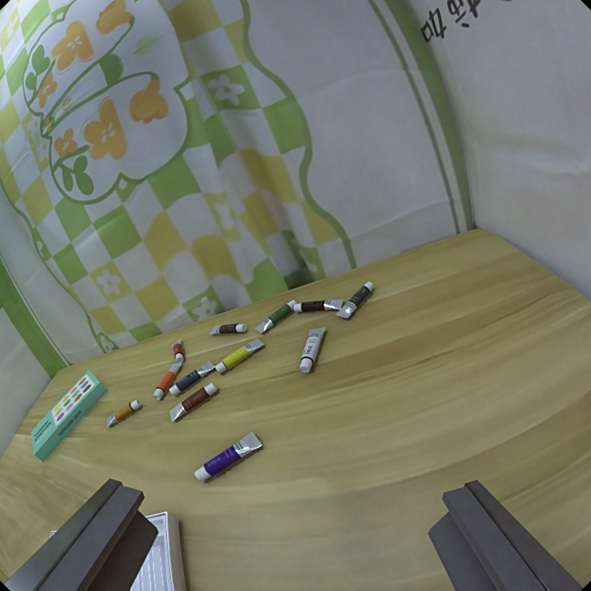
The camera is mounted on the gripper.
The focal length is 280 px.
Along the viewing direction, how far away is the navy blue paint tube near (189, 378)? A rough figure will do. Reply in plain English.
The navy blue paint tube near (189, 378) has a depth from the camera of 12 inches.
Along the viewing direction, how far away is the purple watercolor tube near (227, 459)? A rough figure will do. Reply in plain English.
The purple watercolor tube near (227, 459) has a depth from the camera of 8 inches.
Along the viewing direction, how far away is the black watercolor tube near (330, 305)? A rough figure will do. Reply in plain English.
The black watercolor tube near (330, 305) has a depth from the camera of 14 inches.
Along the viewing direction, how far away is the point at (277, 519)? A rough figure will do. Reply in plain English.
The point at (277, 519) has a depth from the camera of 6 inches.
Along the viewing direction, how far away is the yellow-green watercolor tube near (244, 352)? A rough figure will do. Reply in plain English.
The yellow-green watercolor tube near (244, 352) has a depth from the camera of 13 inches.
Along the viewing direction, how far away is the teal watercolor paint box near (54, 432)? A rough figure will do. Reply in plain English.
The teal watercolor paint box near (54, 432) has a depth from the camera of 11 inches.
